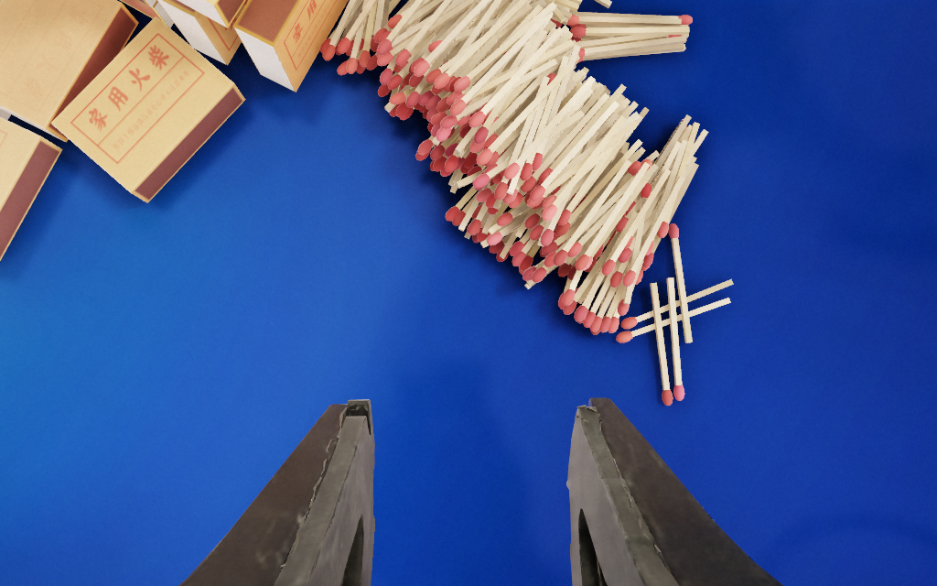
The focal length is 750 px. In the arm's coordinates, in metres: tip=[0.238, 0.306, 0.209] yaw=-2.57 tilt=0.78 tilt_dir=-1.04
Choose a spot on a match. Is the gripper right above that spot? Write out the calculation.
Match: at (489, 152)
Spot straight below the gripper: (452, 404)
Offset right in the image ≈ 0.011 m
Offset up in the image ≈ 0.077 m
Image right, in the arm's axes = (cos(yaw), sin(yaw)) = (cos(-2.57), sin(-2.57)) = (-0.841, -0.541)
Image up, in the arm's axes = (-sin(yaw), cos(yaw)) = (0.541, -0.841)
Move = offset right * image right + offset up * image up = 0.011 * (-0.841, -0.541) + 0.077 * (0.541, -0.841) = (0.032, -0.071) m
Target = tip + move = (0.238, 0.306) + (0.032, -0.071) = (0.270, 0.235) m
Length of the move = sqrt(0.032^2 + (-0.071)^2) = 0.078 m
Lined up (within 0.02 m)? 0.078 >= 0.02, so no
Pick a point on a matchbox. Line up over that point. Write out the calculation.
Matchbox: at (182, 110)
Spot straight below the gripper: (452, 404)
Offset right in the image ≈ -0.090 m
Offset up in the image ≈ 0.097 m
Image right, in the arm's axes = (cos(yaw), sin(yaw)) = (cos(-2.57), sin(-2.57)) = (-0.841, -0.541)
Image up, in the arm's axes = (-sin(yaw), cos(yaw)) = (0.541, -0.841)
Move = offset right * image right + offset up * image up = -0.090 * (-0.841, -0.541) + 0.097 * (0.541, -0.841) = (0.128, -0.033) m
Target = tip + move = (0.238, 0.306) + (0.128, -0.033) = (0.366, 0.273) m
Length of the move = sqrt(0.128^2 + (-0.033)^2) = 0.132 m
Already lined up (within 0.02 m)? 0.132 >= 0.02, so no
